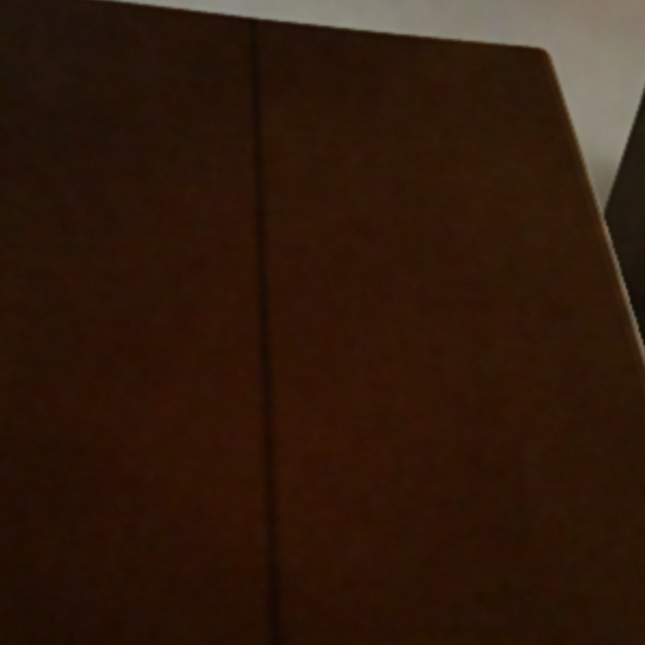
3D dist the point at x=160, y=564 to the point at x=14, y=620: 1.4 centimeters.
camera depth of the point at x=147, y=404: 13.7 centimeters.
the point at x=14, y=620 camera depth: 11.5 centimeters.
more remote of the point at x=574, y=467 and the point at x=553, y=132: The point at x=553, y=132.
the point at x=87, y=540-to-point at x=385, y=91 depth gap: 6.7 centimeters.
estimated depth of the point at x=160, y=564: 12.2 centimeters.
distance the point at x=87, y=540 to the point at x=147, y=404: 1.8 centimeters.
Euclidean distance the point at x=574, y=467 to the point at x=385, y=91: 6.8 centimeters.
